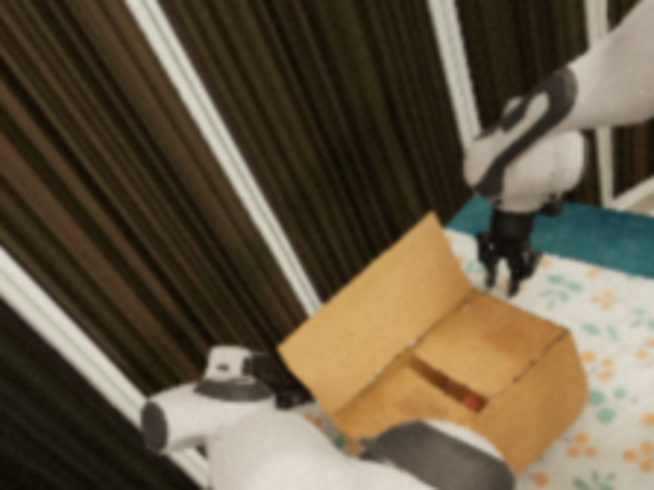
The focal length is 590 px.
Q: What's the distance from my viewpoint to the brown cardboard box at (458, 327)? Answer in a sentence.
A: As far as I can tell, the brown cardboard box at (458, 327) is 1011 millimetres from the camera.
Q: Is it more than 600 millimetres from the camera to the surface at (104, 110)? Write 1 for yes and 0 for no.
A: 1
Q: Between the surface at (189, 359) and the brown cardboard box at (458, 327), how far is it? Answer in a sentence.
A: The straight-line distance between the brown cardboard box at (458, 327) and the surface at (189, 359) is 588 millimetres.
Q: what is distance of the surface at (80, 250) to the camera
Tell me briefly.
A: The surface at (80, 250) sits 1039 millimetres from the camera.
